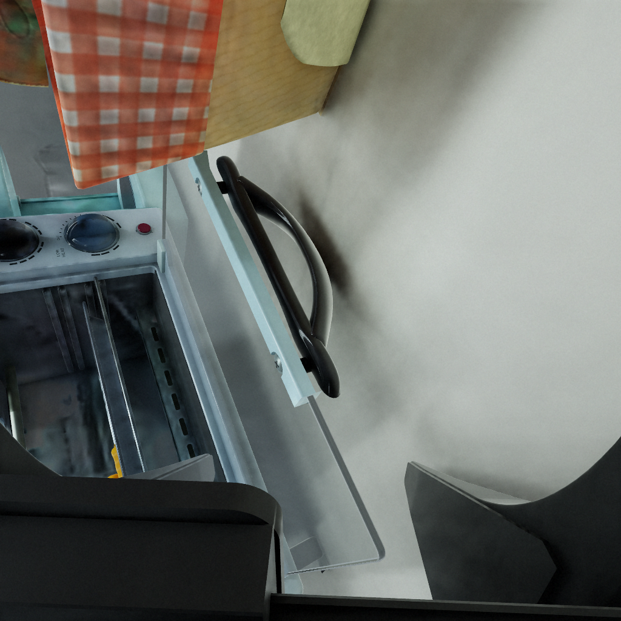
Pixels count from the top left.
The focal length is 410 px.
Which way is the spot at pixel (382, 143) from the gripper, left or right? Hmm, right.
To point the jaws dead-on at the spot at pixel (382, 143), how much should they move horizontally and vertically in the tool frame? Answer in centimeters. The in-plane displacement from the gripper axis to the spot at pixel (382, 143) amounts to 3 centimeters to the right and 11 centimeters up.
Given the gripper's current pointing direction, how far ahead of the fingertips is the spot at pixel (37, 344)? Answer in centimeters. The spot at pixel (37, 344) is 18 centimeters ahead.
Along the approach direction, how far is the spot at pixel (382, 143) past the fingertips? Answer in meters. 0.06 meters or so.
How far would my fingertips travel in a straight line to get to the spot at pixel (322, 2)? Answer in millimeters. 161 millimeters.
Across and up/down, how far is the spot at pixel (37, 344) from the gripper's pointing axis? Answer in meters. It's 0.25 meters to the left and 0.08 meters down.
